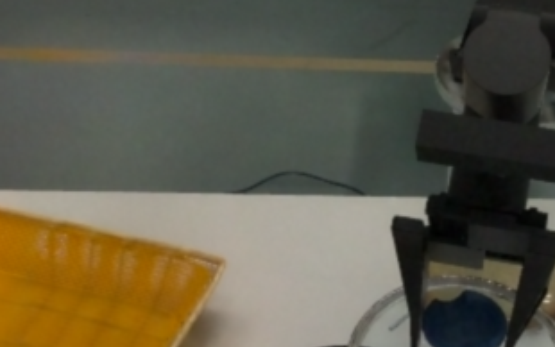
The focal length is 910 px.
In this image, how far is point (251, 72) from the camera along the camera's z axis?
8.334ft

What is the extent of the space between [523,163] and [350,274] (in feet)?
1.389

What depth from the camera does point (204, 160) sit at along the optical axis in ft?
7.433

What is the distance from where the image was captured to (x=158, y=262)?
2.943ft

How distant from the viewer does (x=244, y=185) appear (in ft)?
7.177

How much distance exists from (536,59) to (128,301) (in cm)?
50.6

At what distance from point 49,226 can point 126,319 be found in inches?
4.77

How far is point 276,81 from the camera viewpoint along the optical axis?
250.3cm

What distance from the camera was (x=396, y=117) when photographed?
2.356 metres

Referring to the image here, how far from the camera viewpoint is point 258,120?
2.374 m

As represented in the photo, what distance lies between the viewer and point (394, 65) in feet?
8.319

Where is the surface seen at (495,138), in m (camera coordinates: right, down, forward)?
(0.131, -0.022, 0.540)

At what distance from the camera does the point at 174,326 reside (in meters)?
0.882

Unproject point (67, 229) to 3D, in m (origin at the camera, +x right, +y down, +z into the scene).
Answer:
(-0.200, 0.055, 0.925)

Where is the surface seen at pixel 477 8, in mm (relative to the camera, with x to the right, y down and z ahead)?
(146, -122, 655)

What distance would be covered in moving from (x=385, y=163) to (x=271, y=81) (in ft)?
1.505
